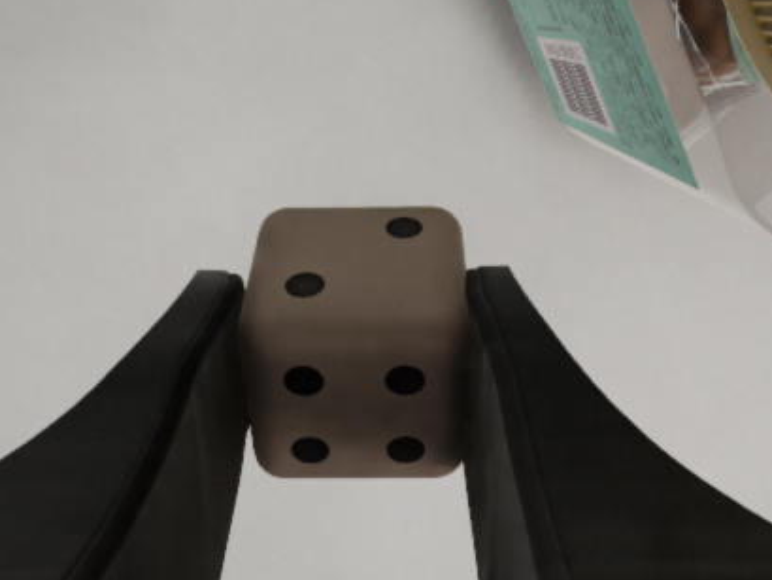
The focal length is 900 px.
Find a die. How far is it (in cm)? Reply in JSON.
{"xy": [323, 322], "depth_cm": 11.1}
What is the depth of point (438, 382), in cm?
11.4
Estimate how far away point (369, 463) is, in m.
0.123
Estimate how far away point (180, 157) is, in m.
0.246
